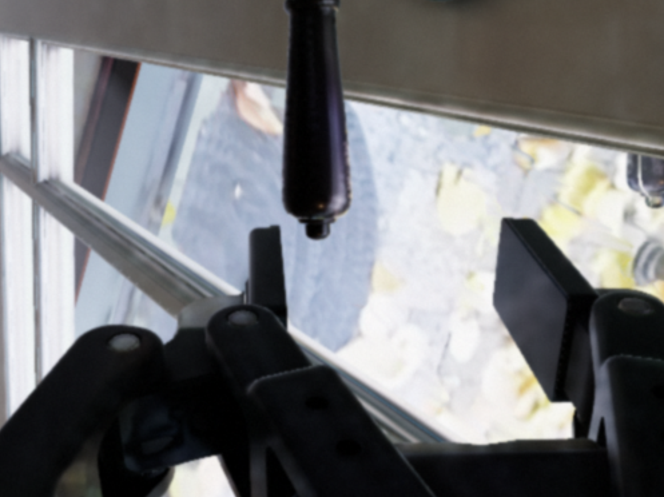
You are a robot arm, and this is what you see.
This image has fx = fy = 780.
Ranking the surface at column 11, row 197 and the surface at column 262, row 287 by depth, the farther comes out as the surface at column 11, row 197.
The camera sees the surface at column 541, row 259 at a depth of 14.9 cm.
The surface at column 421, row 44 is at a depth of 27.3 cm.
The surface at column 648, row 92 sits 20.8 cm from the camera.
Along the camera's viewing axis, the surface at column 43, row 60 is 68.7 cm out.
The camera's distance to the surface at column 92, row 28 comes out to 54.4 cm.
